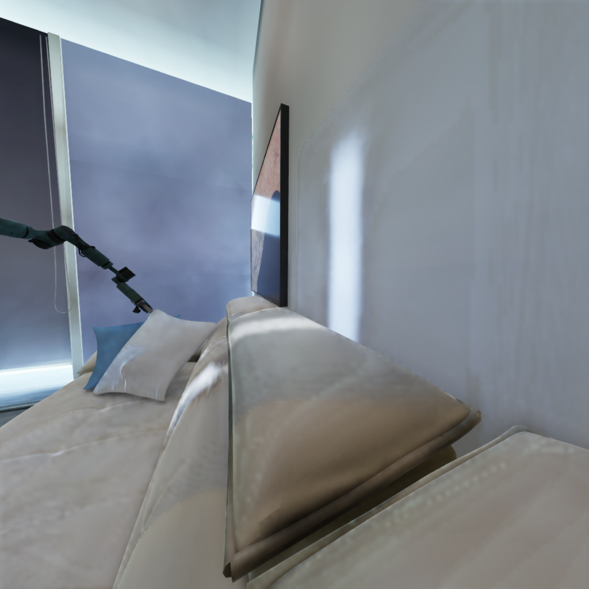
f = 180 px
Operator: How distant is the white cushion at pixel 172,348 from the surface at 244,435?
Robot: About 0.858 m apart.
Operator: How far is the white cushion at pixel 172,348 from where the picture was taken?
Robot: The depth is 0.836 m.
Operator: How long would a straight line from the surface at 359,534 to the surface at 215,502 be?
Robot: 0.168 m
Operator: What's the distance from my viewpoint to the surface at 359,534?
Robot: Approximately 0.093 m.
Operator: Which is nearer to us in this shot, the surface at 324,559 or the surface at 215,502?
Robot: Looks like the surface at 324,559.
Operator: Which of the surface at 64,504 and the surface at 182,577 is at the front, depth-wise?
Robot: The surface at 182,577 is closer.
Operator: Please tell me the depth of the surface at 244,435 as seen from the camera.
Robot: 0.160 m, roughly.
